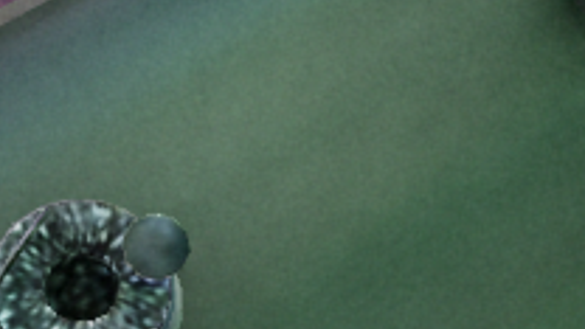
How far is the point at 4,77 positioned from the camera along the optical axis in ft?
1.031

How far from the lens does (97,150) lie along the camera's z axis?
1.023 ft

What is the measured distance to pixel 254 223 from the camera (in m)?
0.314

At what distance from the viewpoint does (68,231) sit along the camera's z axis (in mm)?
251

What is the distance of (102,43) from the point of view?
326mm

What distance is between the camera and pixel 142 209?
308 millimetres

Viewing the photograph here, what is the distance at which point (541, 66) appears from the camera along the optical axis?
0.357m

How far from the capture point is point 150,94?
323mm

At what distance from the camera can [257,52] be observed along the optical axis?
13.23 inches

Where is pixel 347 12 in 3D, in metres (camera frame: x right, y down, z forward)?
(0.017, -0.049, 0.349)

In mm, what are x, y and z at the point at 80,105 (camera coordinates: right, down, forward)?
(-63, -18, 316)
